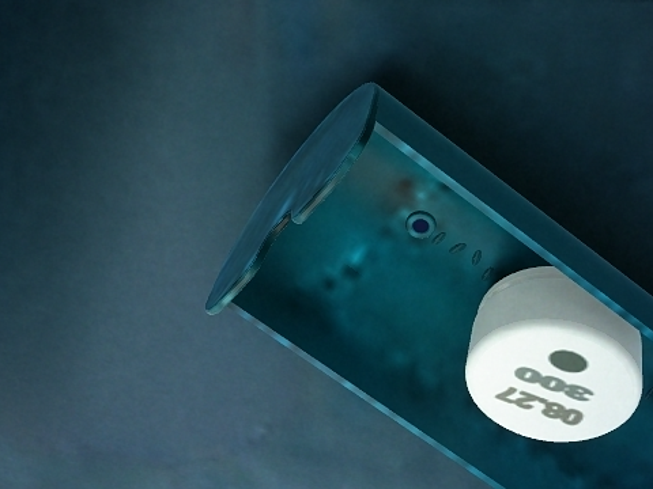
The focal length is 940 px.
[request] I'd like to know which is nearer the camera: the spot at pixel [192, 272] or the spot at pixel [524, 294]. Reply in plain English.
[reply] In this photo, of the spot at pixel [192, 272] and the spot at pixel [524, 294], the one closer to the camera is the spot at pixel [524, 294].
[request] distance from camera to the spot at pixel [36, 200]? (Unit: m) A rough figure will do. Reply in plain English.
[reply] The depth at the spot at pixel [36, 200] is 0.26 m.
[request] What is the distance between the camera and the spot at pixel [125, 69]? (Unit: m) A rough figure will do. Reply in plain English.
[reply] The distance between the lens and the spot at pixel [125, 69] is 0.23 m.
